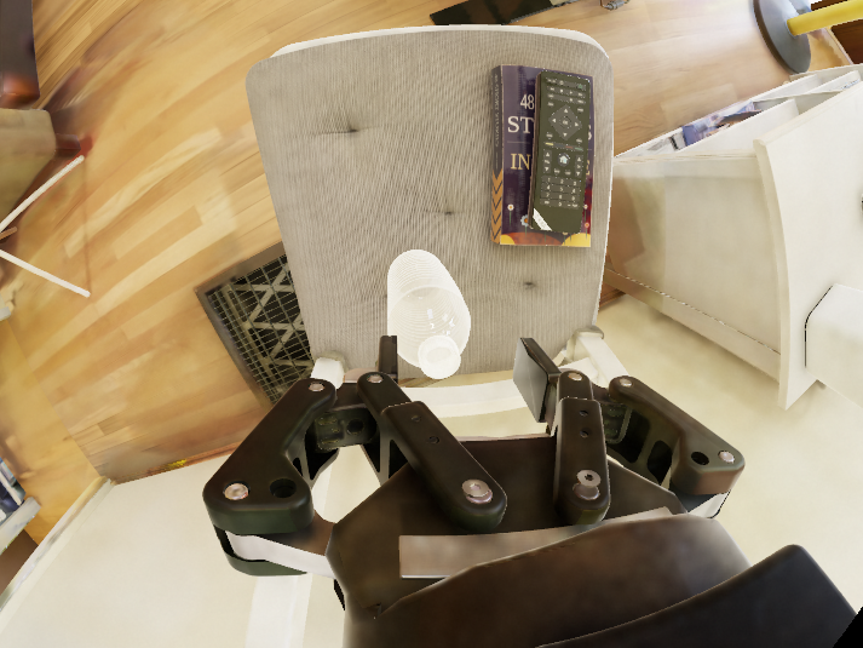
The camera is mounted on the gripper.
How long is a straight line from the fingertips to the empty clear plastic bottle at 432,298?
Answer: 4.0 inches in a straight line.
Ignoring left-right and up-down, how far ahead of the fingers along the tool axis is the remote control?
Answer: 7.8 inches forward.
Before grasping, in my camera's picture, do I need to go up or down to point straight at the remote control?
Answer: In the picture, up.
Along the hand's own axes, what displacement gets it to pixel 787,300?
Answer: It's 16.6 inches to the right, 0.4 inches down and 4.1 inches forward.
